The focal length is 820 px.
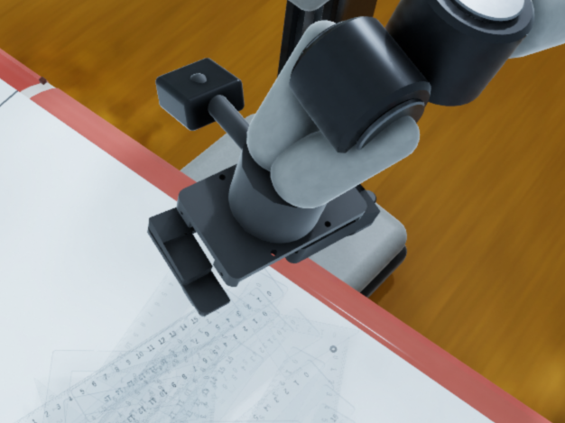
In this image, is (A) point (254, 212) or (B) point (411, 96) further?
(A) point (254, 212)

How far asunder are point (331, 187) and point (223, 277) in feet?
0.303

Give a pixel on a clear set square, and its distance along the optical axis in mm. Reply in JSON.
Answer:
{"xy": [133, 397], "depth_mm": 597}

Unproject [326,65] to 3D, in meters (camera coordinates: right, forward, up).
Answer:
(0.021, 0.398, 0.071)

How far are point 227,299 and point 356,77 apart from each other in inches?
6.53

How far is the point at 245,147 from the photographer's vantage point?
0.452 m

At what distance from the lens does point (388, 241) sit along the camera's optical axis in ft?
5.693

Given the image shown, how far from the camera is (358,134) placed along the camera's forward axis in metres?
0.400

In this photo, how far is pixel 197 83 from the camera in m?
0.504

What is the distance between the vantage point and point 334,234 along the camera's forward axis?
0.513m

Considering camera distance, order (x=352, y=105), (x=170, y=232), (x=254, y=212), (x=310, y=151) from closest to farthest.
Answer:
1. (x=352, y=105)
2. (x=310, y=151)
3. (x=254, y=212)
4. (x=170, y=232)

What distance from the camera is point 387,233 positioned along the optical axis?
1742mm

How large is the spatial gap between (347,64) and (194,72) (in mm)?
150

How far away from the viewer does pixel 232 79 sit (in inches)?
19.89

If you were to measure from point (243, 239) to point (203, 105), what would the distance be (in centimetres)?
8.7

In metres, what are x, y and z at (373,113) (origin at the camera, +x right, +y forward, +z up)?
(0.043, 0.389, 0.047)

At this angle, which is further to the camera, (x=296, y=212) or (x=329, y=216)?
(x=329, y=216)

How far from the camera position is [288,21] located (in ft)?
4.177
